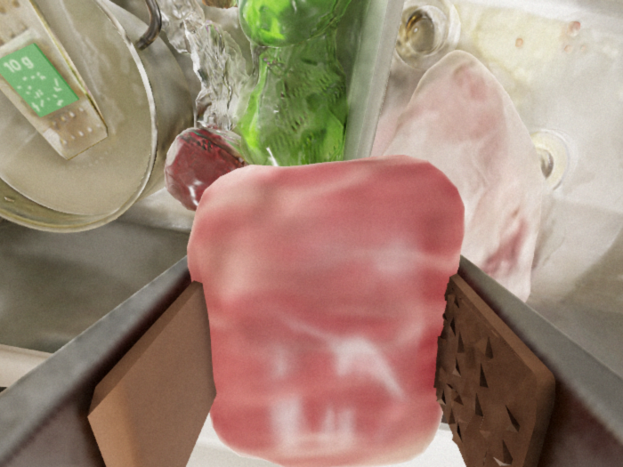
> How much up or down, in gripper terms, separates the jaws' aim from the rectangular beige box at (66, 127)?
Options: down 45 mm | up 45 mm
up 45 mm
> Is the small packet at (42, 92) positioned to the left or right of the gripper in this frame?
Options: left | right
left
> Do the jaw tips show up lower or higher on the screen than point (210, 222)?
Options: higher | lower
lower
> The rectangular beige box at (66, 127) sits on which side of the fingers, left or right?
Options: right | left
left
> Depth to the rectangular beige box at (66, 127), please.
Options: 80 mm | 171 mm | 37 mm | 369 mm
369 mm
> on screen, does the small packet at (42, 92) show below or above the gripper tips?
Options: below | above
above
